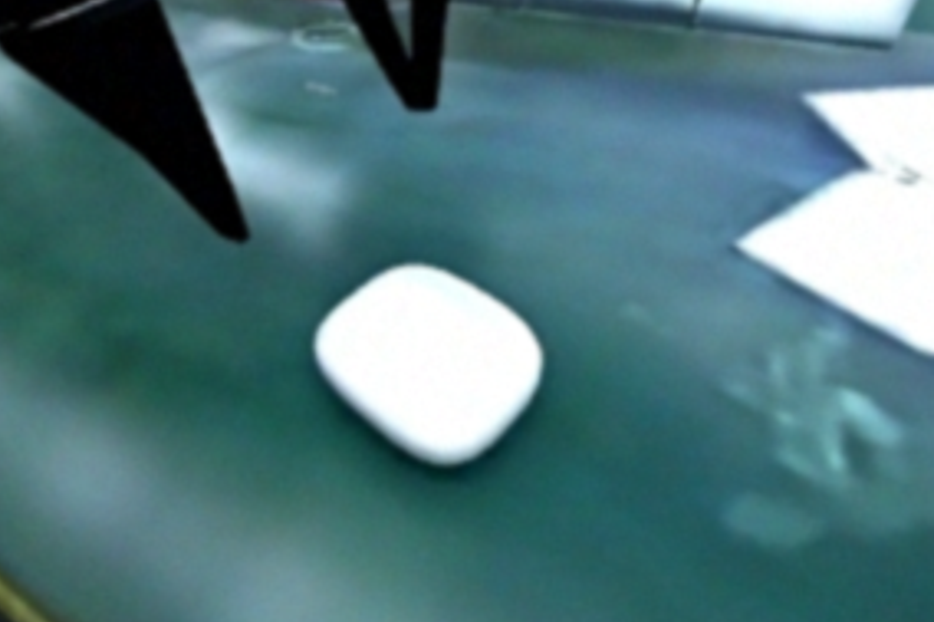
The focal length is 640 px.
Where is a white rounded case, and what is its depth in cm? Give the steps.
Pixel: (455, 353)
Edge pixels: (351, 293), (509, 424)
Apparent span = sqrt((509 - 351)^2 + (424 - 293)^2) = 205 px
Physical span: about 7.8 cm
Distance from the camera = focal length * physical span / apparent span = 640 * 7.8 / 205 = 24.4 cm
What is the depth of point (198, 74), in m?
0.431
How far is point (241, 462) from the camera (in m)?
0.225
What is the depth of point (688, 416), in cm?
22.4
